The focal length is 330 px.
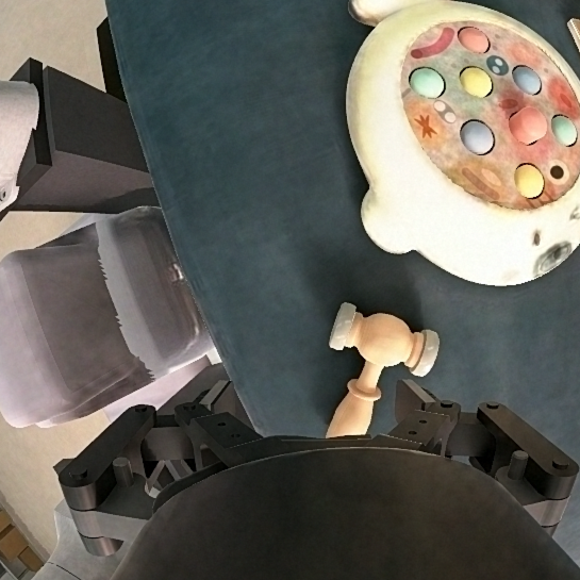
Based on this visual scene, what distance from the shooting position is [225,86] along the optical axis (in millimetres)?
232

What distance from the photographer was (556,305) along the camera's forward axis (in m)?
0.21

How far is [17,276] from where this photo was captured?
285 millimetres

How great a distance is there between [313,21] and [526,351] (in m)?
0.33

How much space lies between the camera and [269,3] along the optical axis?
213 millimetres

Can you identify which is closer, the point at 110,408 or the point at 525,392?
the point at 525,392

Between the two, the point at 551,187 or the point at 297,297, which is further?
the point at 297,297

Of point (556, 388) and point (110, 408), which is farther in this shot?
point (110, 408)

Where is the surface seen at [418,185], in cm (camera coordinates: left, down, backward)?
(-7.5, -6.2, -17.5)

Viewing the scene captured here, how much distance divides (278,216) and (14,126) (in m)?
0.31

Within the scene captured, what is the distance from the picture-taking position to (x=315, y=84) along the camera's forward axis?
0.721 feet

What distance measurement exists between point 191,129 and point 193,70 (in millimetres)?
59

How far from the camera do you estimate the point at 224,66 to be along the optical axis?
23.0 centimetres

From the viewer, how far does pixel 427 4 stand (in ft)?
0.51

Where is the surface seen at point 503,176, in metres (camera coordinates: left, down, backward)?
(-0.128, -0.071, -0.160)

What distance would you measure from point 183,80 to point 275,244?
6.77 inches

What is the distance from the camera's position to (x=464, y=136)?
6.33 inches

